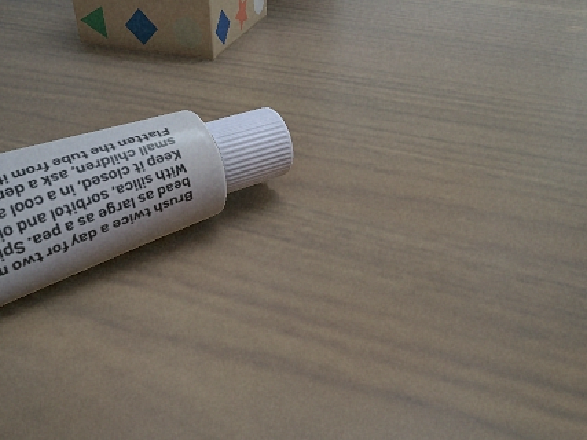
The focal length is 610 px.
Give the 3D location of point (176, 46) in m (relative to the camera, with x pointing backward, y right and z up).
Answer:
(-0.224, -0.043, 0.064)

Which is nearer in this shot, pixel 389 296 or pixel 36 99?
pixel 389 296

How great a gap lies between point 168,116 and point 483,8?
20.1cm

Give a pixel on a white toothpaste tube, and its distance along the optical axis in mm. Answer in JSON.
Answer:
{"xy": [28, 194], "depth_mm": 113}

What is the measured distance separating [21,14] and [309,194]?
18.8 centimetres

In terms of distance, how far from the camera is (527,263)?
12.8 cm

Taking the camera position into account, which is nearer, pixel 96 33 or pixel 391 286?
pixel 391 286

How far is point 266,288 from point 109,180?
0.037m

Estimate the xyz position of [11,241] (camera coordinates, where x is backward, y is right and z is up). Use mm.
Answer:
(-111, -51, -4)

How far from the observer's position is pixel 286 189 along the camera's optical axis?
152mm

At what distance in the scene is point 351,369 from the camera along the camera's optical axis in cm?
10.5

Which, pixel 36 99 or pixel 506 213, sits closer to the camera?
pixel 506 213

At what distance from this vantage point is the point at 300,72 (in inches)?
8.45

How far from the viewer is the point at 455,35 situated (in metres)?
0.248

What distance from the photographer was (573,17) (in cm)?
26.8

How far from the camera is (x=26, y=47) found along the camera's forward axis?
234 millimetres

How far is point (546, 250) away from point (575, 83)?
0.102 metres

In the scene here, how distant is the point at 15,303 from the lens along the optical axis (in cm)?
11.9
